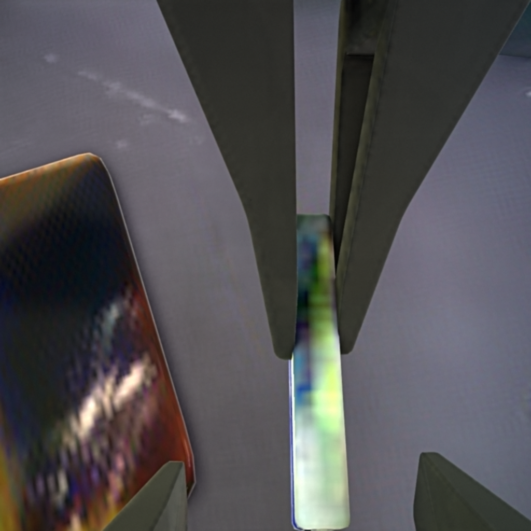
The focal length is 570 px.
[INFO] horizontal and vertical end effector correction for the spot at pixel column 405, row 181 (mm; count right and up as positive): +16, +52
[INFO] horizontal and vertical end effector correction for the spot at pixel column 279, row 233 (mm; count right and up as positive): -4, +44
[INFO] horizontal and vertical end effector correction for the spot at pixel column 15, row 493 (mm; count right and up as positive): -95, -77
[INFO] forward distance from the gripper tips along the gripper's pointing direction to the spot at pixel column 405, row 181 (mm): 10
